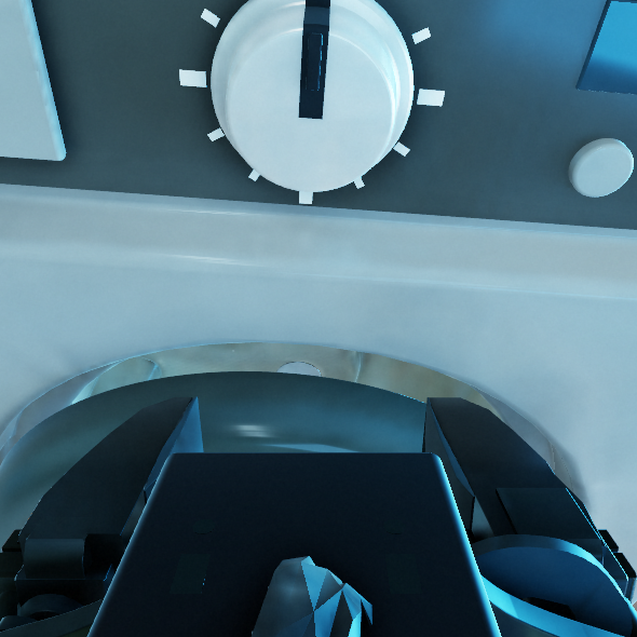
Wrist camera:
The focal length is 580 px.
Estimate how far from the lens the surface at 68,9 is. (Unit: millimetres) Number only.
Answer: 135
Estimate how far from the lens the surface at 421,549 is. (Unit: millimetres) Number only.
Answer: 46
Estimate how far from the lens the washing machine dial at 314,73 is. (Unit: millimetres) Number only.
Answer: 124
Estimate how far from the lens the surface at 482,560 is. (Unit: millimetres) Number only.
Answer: 74
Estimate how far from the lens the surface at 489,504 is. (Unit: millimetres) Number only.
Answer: 91
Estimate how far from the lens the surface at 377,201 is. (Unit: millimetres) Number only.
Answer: 168
